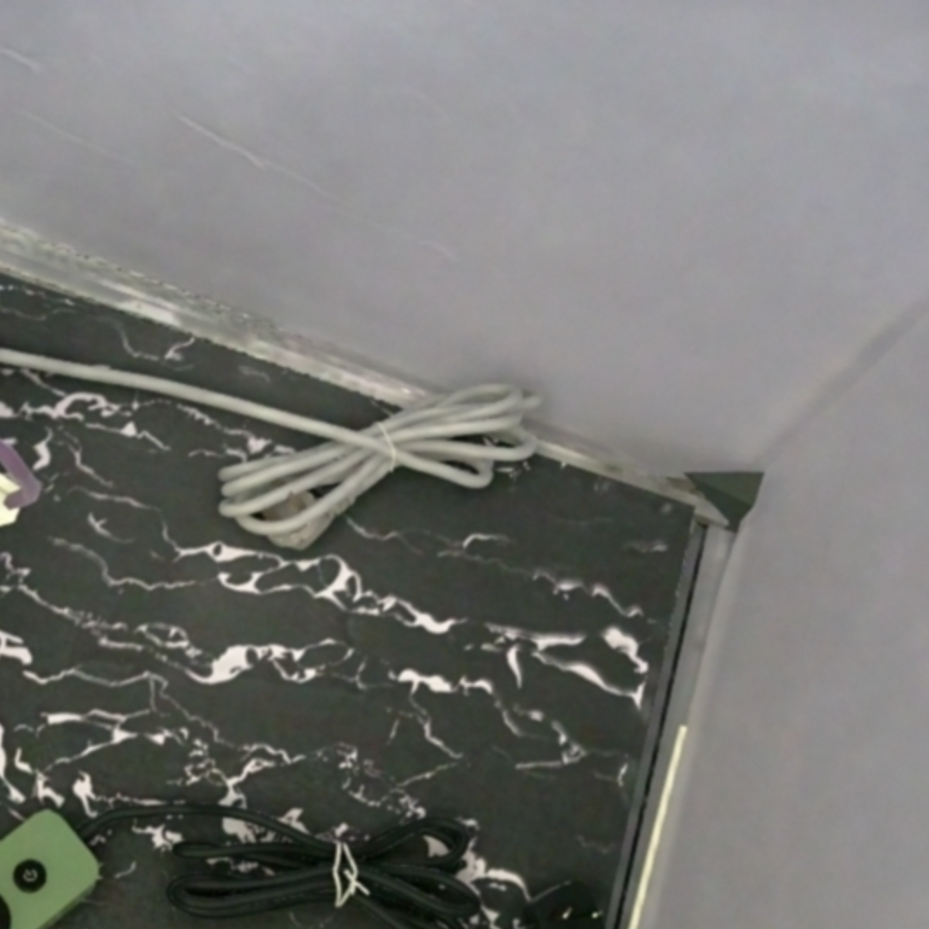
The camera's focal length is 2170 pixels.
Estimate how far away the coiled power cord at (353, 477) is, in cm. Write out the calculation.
True size: about 17.1 cm
Endpoints: (235, 518), (520, 420)
Size in pixels = sqrt((520 - 235)^2 + (518 - 420)^2) = 301 px
Distance from the camera = focal length * true size / size in pixels = 2170 * 17.1 / 301 = 123.3 cm
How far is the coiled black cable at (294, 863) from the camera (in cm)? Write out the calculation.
True size: about 15.7 cm
Endpoints: (171, 844), (475, 891)
Size in pixels = sqrt((475 - 171)^2 + (891 - 844)^2) = 308 px
Distance from the camera = focal length * true size / size in pixels = 2170 * 15.7 / 308 = 110.6 cm
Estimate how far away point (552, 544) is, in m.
1.208
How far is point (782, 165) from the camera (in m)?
0.976
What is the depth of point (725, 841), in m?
1.072
